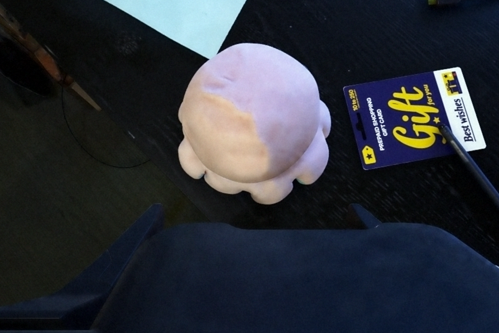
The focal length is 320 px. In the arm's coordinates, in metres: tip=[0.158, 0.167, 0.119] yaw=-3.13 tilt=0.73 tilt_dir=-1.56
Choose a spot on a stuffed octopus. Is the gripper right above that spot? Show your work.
Stuffed octopus: at (279, 115)
Spot straight below the gripper: (244, 208)
Gap right in the image ≈ 0.020 m
Gap up in the image ≈ 0.063 m
Image right, in the arm's axes = (cos(yaw), sin(yaw)) = (cos(-3.13), sin(-3.13)) = (-1.000, -0.012)
Image up, in the arm's axes = (-sin(yaw), cos(yaw)) = (0.012, -1.000)
Move = gap right × image right + gap up × image up = 0.020 × (-1.000, -0.012) + 0.063 × (0.012, -1.000) = (-0.019, -0.063) m
Target = tip + move = (0.158, 0.167) + (-0.019, -0.063) = (0.139, 0.104) m
Length of the move = √((-0.019)² + (-0.063)²) = 0.066 m
Lined up (within 0.02 m)? 0.066 ≥ 0.02, so no
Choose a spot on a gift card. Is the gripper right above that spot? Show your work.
Gift card: at (400, 123)
Spot straight below the gripper: (244, 208)
Gap right in the image ≈ 0.165 m
Gap up in the image ≈ 0.089 m
Image right, in the arm's axes = (cos(yaw), sin(yaw)) = (cos(-3.13), sin(-3.13)) = (-1.000, -0.012)
Image up, in the arm's axes = (-sin(yaw), cos(yaw)) = (0.012, -1.000)
Move = gap right × image right + gap up × image up = 0.165 × (-1.000, -0.012) + 0.089 × (0.012, -1.000) = (-0.164, -0.091) m
Target = tip + move = (0.158, 0.167) + (-0.164, -0.091) = (-0.006, 0.076) m
Length of the move = √((-0.164)² + (-0.091)²) = 0.188 m
Lined up (within 0.02 m)? 0.188 ≥ 0.02, so no
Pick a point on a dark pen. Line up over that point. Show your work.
Dark pen: at (474, 171)
Spot straight below the gripper: (244, 208)
Gap right in the image ≈ 0.232 m
Gap up in the image ≈ 0.037 m
Image right, in the arm's axes = (cos(yaw), sin(yaw)) = (cos(-3.13), sin(-3.13)) = (-1.000, -0.012)
Image up, in the arm's axes = (-sin(yaw), cos(yaw)) = (0.012, -1.000)
Move = gap right × image right + gap up × image up = 0.232 × (-1.000, -0.012) + 0.037 × (0.012, -1.000) = (-0.232, -0.040) m
Target = tip + move = (0.158, 0.167) + (-0.232, -0.040) = (-0.074, 0.127) m
Length of the move = √((-0.232)² + (-0.040)²) = 0.235 m
Lined up before the move (within 0.02 m)? 0.235 ≥ 0.02, so no
